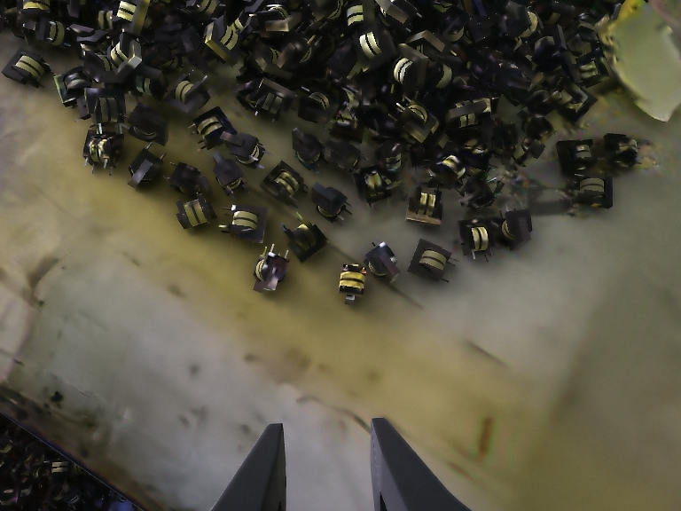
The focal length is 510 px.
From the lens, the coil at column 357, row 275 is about 0.209 meters away.
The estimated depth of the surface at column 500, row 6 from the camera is 0.226 meters.
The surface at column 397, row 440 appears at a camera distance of 0.094 meters.
